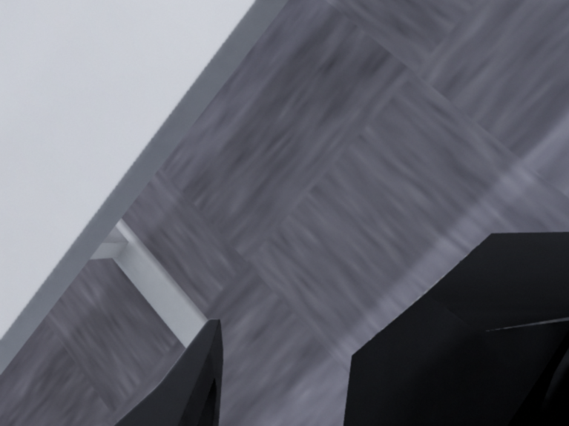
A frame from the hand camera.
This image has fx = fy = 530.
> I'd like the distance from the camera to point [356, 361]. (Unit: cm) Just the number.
2.1
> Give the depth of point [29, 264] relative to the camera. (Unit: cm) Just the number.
31.5
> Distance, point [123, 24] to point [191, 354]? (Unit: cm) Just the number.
23.5
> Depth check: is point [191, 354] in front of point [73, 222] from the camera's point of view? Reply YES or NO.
YES.
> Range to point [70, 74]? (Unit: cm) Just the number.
30.8
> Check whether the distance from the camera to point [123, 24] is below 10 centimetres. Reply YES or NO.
NO.
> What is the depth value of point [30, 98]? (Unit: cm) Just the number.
32.0
